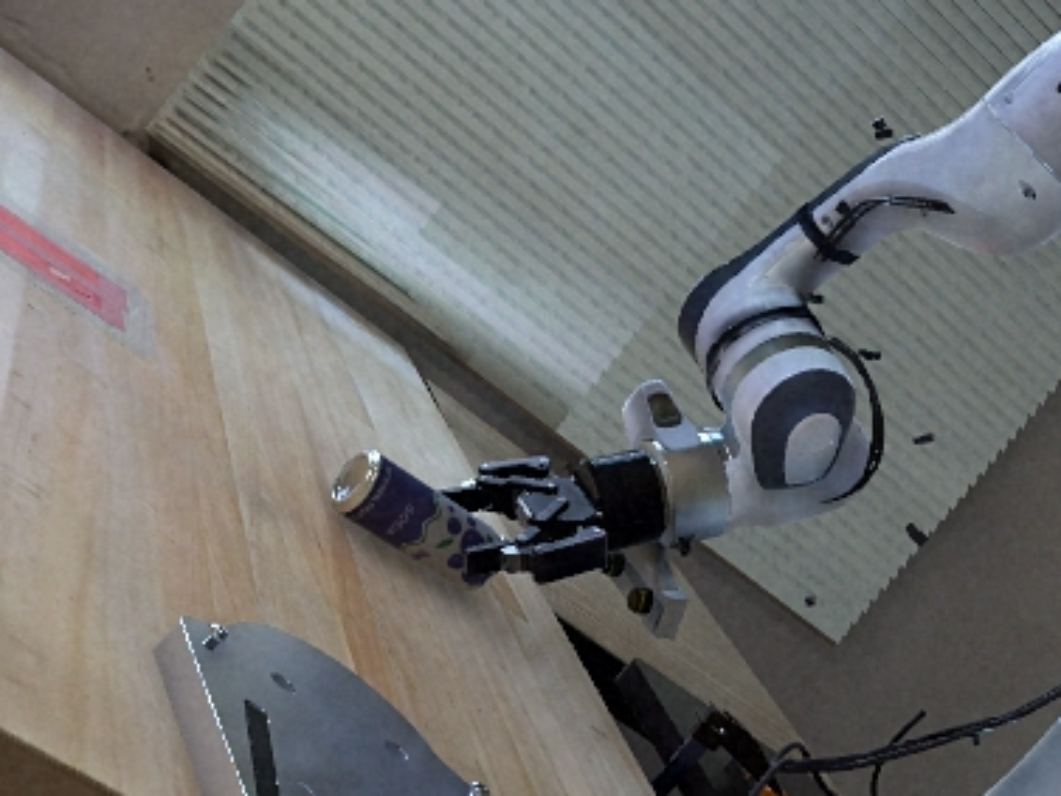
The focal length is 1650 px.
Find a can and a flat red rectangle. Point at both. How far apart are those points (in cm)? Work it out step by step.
Can: pixel (392, 518), depth ≈ 120.6 cm
Flat red rectangle: pixel (9, 246), depth ≈ 119.9 cm
Offset in the image plane ≈ 34.0 cm
Depth offset = 120.6 - 119.9 = 0.7 cm
Straight-line distance = √(offset in the image plane² + depth offset²) = √(34.0² + 0.7²) = 34.0 cm
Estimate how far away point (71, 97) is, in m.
1.97
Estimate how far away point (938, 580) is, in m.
2.53
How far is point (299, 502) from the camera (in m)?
1.17
